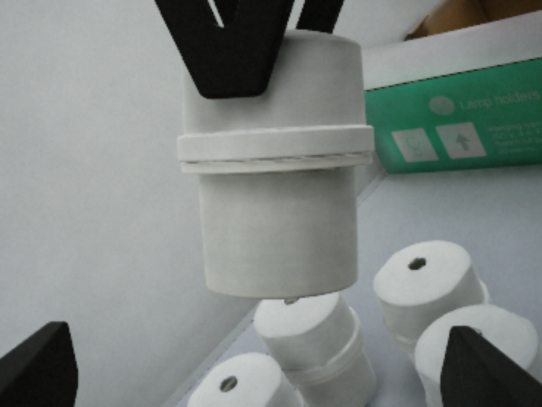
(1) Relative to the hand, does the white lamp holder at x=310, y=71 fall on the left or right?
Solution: right
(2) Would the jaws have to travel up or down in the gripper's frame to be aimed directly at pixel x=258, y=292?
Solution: down
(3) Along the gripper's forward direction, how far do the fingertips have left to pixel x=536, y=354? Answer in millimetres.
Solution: 84
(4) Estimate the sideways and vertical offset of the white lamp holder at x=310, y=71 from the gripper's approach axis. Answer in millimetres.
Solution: 11 right; 29 up
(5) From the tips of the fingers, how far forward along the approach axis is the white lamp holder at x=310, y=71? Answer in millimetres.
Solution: 57
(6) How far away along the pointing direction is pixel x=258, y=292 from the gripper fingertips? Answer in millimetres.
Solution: 36
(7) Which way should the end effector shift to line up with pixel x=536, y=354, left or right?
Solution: right
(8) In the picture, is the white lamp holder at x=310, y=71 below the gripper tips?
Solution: no
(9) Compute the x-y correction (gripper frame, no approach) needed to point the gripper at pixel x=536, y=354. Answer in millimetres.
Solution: 97 right; 85 down
